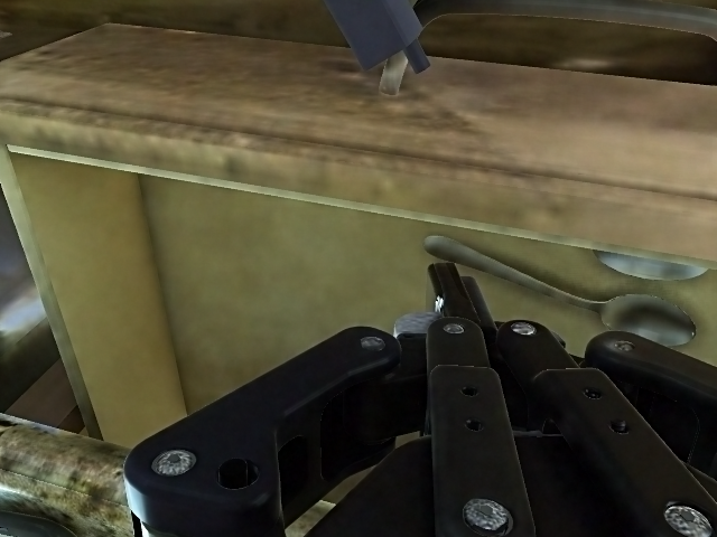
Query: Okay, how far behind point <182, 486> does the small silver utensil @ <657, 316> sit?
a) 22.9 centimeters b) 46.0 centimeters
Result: a
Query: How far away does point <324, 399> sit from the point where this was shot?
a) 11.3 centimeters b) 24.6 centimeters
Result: a
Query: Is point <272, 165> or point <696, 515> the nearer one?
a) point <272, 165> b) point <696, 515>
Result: b
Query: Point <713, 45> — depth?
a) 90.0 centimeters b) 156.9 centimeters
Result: a
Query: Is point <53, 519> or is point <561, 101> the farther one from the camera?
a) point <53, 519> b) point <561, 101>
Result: a
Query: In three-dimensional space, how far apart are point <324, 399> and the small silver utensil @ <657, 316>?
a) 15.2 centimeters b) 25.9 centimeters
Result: b
